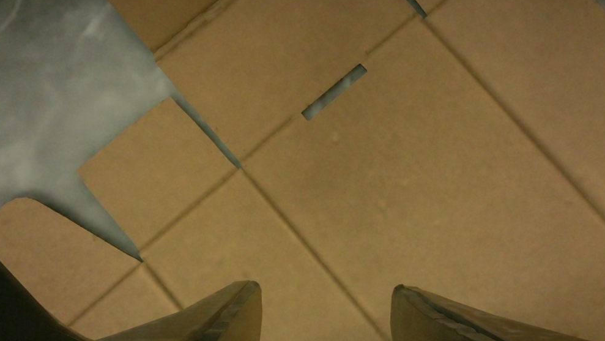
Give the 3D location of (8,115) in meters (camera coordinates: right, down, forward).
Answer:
(-0.113, -0.021, 0.218)

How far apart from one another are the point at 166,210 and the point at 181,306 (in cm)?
3.6

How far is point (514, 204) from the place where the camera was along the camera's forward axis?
0.213m

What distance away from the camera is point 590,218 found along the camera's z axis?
0.213 meters

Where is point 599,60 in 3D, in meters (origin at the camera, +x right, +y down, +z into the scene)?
(0.109, -0.040, 0.209)

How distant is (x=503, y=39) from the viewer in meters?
0.216

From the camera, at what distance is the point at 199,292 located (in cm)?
20.8

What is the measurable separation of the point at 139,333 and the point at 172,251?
0.144m

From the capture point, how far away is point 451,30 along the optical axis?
8.63 inches

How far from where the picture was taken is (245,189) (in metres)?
0.214

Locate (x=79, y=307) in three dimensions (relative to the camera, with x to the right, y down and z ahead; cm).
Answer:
(-8.1, 5.0, 20.7)

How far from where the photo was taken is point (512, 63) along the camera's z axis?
0.216 meters

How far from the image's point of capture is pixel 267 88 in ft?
0.715

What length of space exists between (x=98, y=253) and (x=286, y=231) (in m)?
0.069

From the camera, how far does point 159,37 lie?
0.708 ft

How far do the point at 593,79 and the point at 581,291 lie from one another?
78 millimetres

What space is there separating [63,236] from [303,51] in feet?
0.370

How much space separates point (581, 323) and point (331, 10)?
0.490ft
